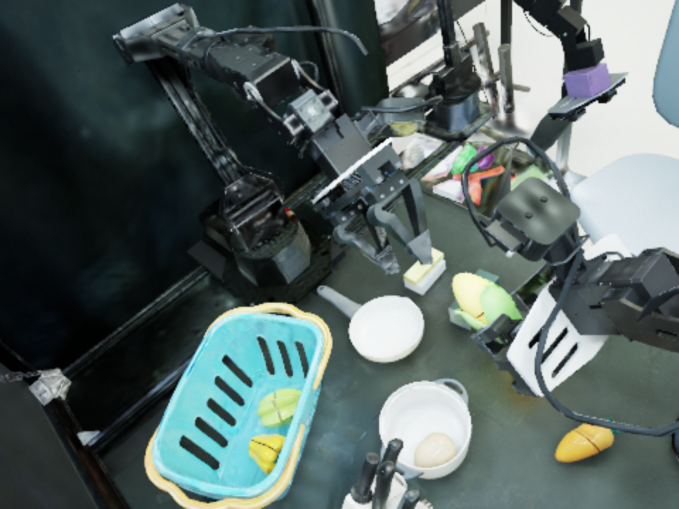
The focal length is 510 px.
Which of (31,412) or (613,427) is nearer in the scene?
(613,427)

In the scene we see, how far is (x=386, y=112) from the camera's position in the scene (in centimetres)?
50.8

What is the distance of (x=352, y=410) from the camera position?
0.746 m

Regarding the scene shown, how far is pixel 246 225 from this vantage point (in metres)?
0.833

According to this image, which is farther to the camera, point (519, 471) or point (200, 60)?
point (519, 471)

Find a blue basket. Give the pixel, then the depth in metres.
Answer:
[167, 455], 0.639 metres

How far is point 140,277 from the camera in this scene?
97.8 cm

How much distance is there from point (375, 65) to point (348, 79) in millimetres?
115

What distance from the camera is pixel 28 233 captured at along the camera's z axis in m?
0.759

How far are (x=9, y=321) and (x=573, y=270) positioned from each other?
817 mm

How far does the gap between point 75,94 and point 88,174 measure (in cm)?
12.2

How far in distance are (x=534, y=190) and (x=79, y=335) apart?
0.832 meters

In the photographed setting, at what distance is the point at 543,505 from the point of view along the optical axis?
0.611m

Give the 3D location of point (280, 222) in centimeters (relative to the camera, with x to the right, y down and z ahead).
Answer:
(-10.0, -5.4, 87.8)

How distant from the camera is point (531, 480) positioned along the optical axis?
24.89 inches

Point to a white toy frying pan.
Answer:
(402, 321)

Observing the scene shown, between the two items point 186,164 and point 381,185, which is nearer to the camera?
point 381,185

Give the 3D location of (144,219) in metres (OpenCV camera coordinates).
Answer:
(-0.350, -0.062, 0.924)

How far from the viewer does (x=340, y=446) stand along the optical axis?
2.345 feet
